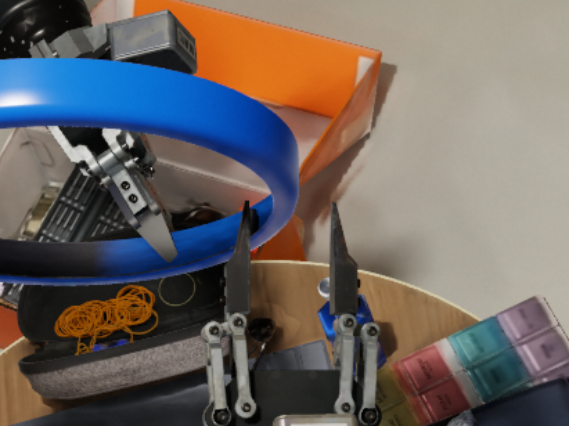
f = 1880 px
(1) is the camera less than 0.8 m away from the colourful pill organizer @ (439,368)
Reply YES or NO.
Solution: NO.
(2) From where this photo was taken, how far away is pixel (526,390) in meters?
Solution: 1.31
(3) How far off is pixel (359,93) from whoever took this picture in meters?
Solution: 1.77
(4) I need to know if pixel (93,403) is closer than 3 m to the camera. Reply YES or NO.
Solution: YES.
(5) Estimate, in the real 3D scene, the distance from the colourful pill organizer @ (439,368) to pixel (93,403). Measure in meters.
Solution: 0.26
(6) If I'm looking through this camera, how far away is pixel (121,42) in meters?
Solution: 1.14
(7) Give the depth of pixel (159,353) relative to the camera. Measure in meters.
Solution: 1.36
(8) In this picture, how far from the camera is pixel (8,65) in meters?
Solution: 0.89
